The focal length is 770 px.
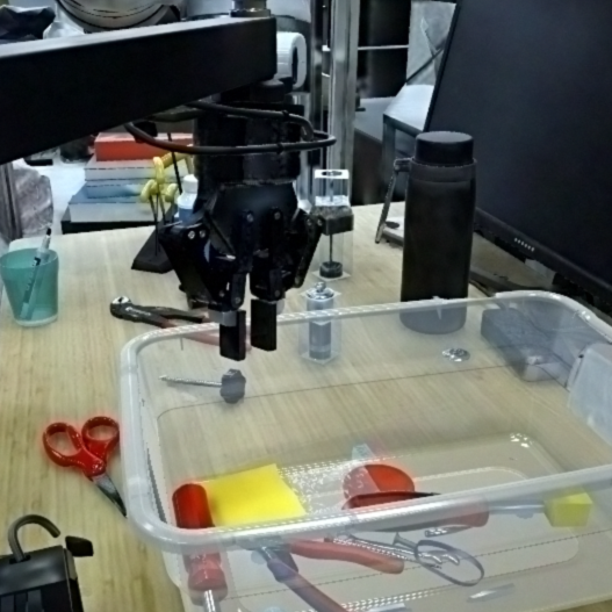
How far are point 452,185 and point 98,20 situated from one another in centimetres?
45.4

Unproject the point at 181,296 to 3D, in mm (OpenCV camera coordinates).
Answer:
(-171, -13, 1056)

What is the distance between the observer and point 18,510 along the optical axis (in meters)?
0.642

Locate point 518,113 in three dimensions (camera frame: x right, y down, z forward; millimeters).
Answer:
(284, -258, 1044)

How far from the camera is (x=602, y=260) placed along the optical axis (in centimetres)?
86.9

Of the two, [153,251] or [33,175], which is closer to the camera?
[153,251]

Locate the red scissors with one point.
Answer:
[103, 447]

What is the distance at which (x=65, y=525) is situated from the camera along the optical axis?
62.5 cm

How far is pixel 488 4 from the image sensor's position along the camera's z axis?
3.736 ft

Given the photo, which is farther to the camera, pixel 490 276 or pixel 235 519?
pixel 490 276

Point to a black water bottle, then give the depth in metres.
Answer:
[448,208], 0.875 metres

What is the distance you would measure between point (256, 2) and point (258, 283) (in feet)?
0.821

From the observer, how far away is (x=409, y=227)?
2.979 feet

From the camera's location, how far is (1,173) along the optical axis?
1310 mm

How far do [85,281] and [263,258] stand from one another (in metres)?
0.626

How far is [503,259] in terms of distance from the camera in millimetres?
1181

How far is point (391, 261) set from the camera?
117.5 centimetres

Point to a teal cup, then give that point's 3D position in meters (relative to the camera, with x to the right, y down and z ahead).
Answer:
(26, 282), at (-0.342, -0.028, 0.934)

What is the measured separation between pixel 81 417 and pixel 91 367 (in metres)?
0.107

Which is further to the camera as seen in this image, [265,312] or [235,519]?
[235,519]
